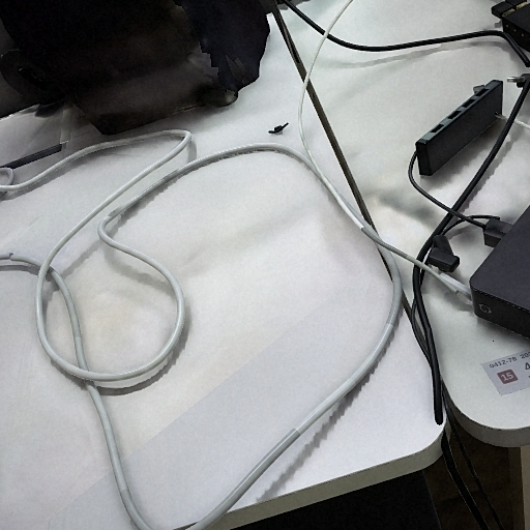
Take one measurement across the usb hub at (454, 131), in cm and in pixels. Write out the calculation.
True span ≈ 11.4 cm
Opposite edges: (418, 163), (503, 91)
Span in pixels = sqrt((503 - 418)^2 + (163 - 91)^2) = 111 px
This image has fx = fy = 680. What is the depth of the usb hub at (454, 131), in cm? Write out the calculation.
Distance from the camera = focal length * true span / span in pixels = 680 * 11.4 / 111 = 69.8 cm
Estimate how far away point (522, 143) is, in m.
0.65
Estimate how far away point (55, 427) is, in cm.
58.9
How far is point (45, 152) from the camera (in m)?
0.95
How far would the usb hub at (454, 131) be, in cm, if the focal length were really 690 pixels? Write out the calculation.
Distance from the camera = focal length * true span / span in pixels = 690 * 11.4 / 111 = 70.9 cm
